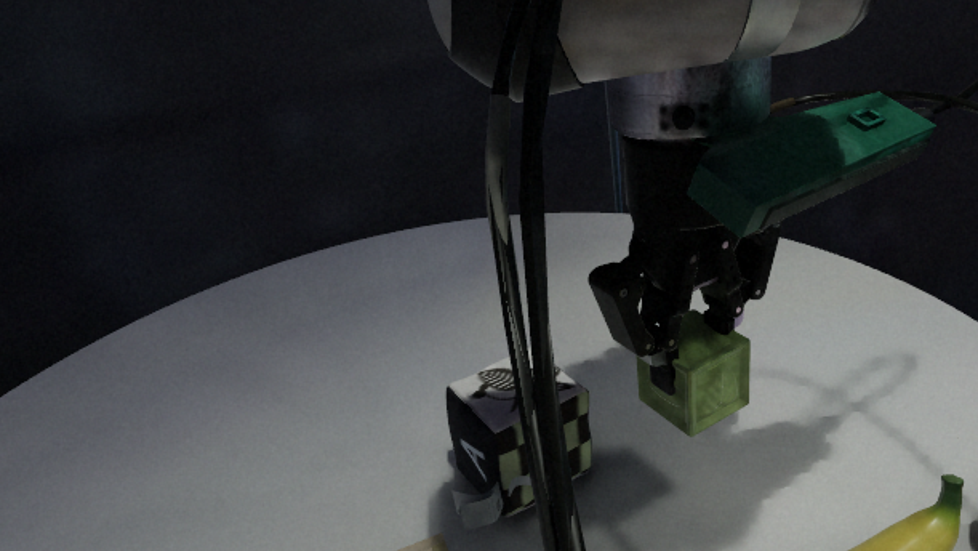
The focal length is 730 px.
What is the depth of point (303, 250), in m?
1.149
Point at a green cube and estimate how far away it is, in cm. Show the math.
Location: (721, 364)
Endpoints: (655, 411), (742, 336)
Size in the image = √((742 - 655)² + (411 - 336)²) = 115 px
True size ≈ 7.8 cm
Distance from the camera = focal length × true size / size in the image = 730 × 7.8 / 115 = 49.5 cm
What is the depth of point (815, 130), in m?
0.353
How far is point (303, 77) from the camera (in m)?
1.054
